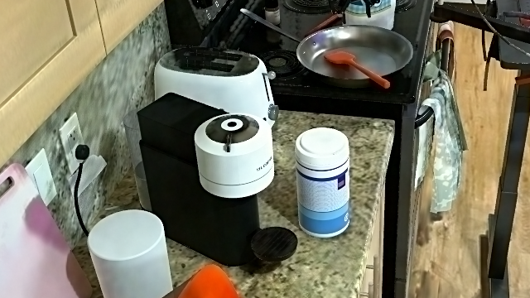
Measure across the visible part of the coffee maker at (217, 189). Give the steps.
Physical span ≈ 31.5 cm
Endpoints: (214, 107), (220, 264)
Apparent span = √((220 - 214)² + (264 - 107)²) = 157 px
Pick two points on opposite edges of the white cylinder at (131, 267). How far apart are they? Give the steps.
Physical span ≈ 12.5 cm
Endpoints: (98, 278), (168, 257)
Apparent span = √((168 - 98)² + (278 - 257)²) = 73 px
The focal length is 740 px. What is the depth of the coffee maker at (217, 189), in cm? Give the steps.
Distance from the camera = focal length · physical span / apparent span = 740 · 31.5 / 157 = 148.5 cm
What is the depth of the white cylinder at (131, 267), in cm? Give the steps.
Distance from the camera = focal length · physical span / apparent span = 740 · 12.5 / 73 = 126.7 cm
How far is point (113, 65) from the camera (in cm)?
163.4
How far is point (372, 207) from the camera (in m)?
1.615
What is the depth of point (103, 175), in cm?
163.2
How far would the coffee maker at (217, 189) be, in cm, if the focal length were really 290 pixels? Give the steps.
Distance from the camera = focal length · physical span / apparent span = 290 · 31.5 / 157 = 58.2 cm
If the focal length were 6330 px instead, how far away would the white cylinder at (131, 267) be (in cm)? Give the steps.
Distance from the camera = focal length · physical span / apparent span = 6330 · 12.5 / 73 = 1083.9 cm
